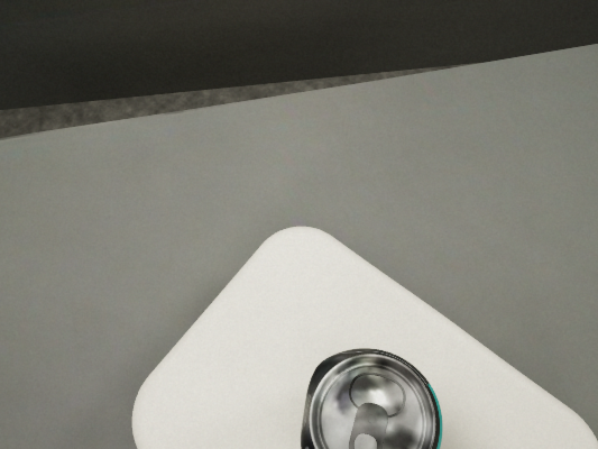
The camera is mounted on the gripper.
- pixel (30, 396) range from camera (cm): 44.1
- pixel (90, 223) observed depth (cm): 50.4
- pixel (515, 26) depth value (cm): 138.0
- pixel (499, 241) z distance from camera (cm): 46.4
